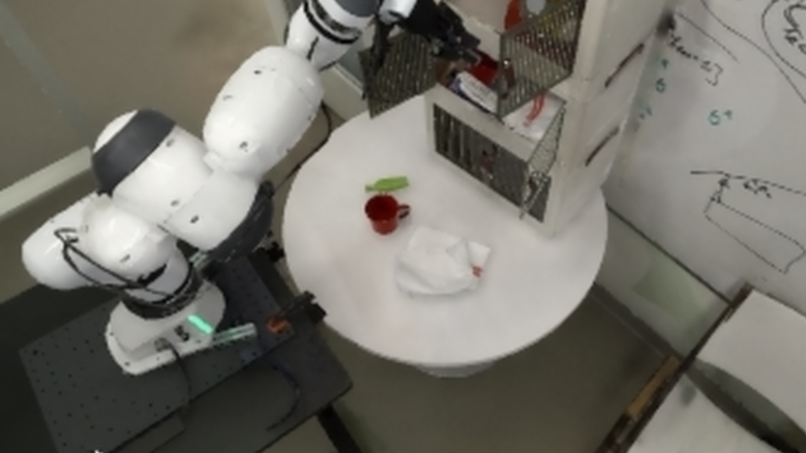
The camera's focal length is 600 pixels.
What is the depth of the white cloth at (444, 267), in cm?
165.7
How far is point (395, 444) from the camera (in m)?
2.066
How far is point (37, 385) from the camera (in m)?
1.178
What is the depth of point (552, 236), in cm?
166.6
